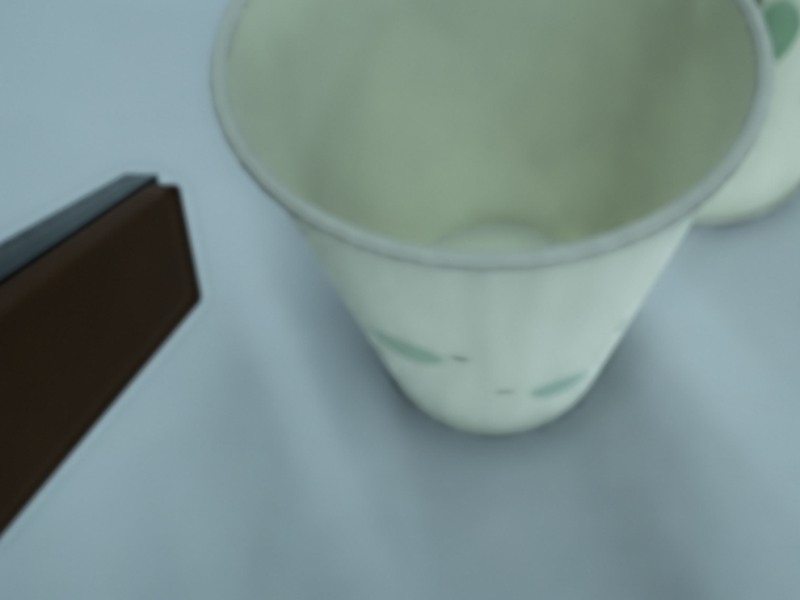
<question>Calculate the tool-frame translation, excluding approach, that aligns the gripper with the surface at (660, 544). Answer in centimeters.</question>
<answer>The sideways and vertical offset from the gripper's axis to the surface at (660, 544) is 3.1 centimeters to the right and 7.5 centimeters down.</answer>
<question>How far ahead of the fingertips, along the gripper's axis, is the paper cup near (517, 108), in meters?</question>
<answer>The axial distance from the jaws to the paper cup near (517, 108) is 0.071 meters.</answer>
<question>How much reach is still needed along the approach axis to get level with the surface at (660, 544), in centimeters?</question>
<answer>The gripper's remaining advance to be level with the surface at (660, 544) is 2.8 centimeters.</answer>
